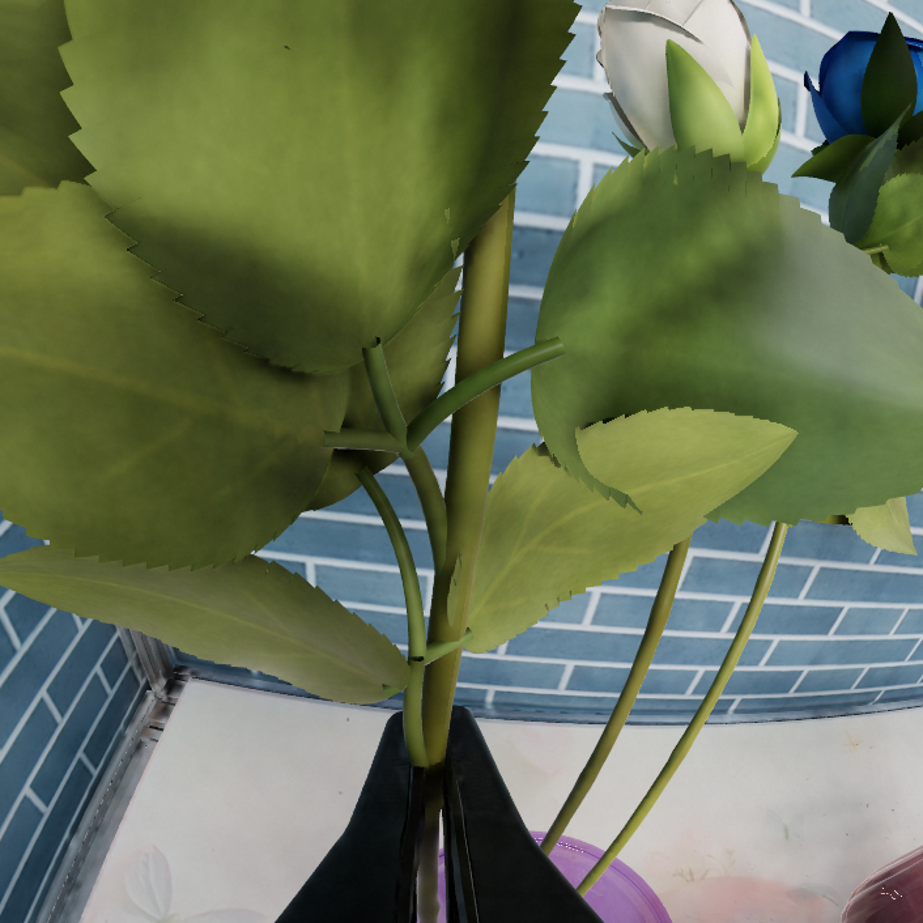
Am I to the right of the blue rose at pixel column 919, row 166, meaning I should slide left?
no
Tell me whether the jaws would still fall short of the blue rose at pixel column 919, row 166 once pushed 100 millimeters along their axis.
no
